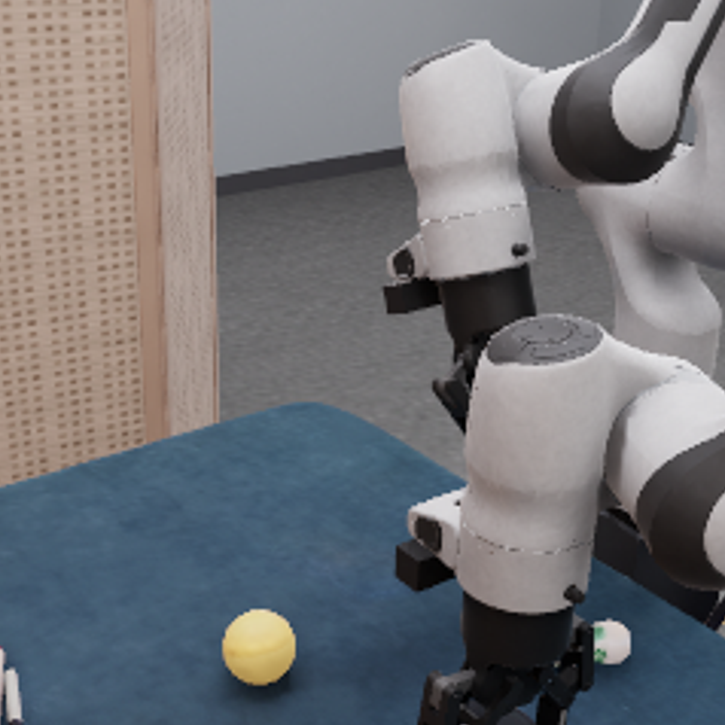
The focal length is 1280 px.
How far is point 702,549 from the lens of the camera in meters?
0.71

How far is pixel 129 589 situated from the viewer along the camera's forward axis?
1.25m

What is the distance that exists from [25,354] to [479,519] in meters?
1.18

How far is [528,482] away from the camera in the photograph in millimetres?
771

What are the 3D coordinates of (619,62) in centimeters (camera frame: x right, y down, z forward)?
(19.0, -22.2, 94.3)

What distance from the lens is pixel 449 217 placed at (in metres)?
0.99

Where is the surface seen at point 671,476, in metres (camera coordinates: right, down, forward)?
(0.175, 0.065, 0.719)

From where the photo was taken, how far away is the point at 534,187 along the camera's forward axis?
3.466ft

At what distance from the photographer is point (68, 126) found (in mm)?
1750

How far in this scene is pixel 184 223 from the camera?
2.08 meters

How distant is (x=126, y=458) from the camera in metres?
1.50

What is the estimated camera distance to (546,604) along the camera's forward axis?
807 mm

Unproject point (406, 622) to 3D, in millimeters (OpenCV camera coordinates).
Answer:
(42, 248, 1213)
